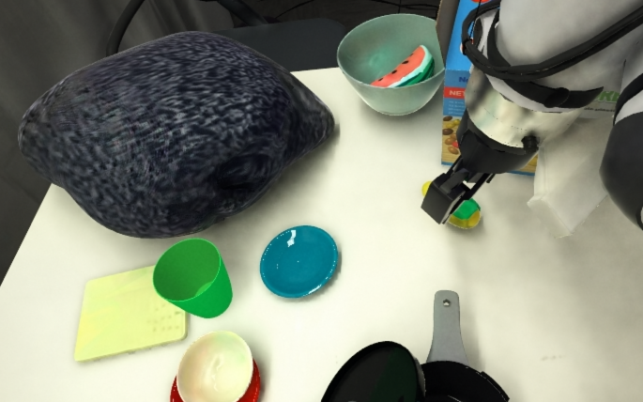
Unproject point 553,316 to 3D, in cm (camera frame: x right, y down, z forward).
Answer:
(24.4, 12.1, 49.8)

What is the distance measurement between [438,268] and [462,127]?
0.190 metres

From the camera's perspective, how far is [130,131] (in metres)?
0.542

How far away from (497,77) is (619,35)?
80 millimetres

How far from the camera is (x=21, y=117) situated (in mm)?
1017

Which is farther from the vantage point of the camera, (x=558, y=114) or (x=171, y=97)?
(x=171, y=97)

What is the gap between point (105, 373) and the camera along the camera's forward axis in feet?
1.812

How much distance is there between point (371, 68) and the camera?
742 millimetres

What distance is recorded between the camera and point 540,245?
548 millimetres

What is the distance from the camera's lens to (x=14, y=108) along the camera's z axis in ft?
3.284

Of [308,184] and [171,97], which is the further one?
[308,184]

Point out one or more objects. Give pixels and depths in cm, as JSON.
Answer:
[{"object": "small blue plate", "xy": [298, 276], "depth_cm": 57.5}, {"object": "green plastic cup", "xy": [206, 285], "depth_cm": 59.5}, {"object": "yellow cutting board", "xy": [110, 325], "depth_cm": 57.8}, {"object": "cream bowl", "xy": [211, 383], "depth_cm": 51.4}]

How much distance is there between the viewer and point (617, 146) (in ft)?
0.834

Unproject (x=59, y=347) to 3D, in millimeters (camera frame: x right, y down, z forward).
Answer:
(-318, 177, 583)

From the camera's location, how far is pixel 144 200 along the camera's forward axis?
514 mm

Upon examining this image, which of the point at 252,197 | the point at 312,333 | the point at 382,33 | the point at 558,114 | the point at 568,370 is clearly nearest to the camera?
the point at 558,114

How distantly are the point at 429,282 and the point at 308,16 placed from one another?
2.002 metres

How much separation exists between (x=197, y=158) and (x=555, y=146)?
1.158 feet
